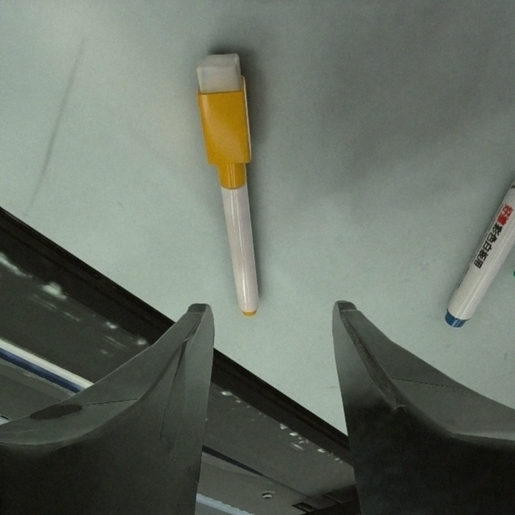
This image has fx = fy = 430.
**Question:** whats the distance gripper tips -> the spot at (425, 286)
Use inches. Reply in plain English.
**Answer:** 3.5 inches in a straight line.

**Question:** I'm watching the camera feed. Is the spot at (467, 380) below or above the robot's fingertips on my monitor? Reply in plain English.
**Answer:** The spot at (467, 380) appears below the robot's fingertips in the image.

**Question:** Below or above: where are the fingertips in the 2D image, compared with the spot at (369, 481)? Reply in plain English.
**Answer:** In the 2D image, the fingertips are above the spot at (369, 481).

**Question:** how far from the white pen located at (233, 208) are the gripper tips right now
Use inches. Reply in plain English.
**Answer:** Around 1.3 inches, I'd say.

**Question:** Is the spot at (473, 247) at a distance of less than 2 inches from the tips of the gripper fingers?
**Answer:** nope

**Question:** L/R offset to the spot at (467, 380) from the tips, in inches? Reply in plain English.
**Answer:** 4.6 inches right.

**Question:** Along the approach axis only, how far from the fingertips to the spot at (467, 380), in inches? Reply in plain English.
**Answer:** 0.8 inches forward.

